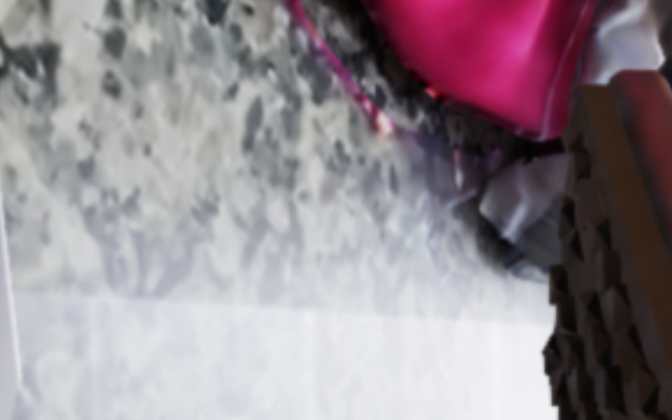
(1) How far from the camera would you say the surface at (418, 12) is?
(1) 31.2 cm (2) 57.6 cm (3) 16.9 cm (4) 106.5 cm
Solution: 1
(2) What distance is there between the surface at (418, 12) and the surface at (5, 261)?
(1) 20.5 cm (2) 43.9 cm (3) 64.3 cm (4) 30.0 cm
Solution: 1
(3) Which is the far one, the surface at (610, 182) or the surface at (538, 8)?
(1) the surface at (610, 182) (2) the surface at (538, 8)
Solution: 2
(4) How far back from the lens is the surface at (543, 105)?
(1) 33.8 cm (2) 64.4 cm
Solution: 1
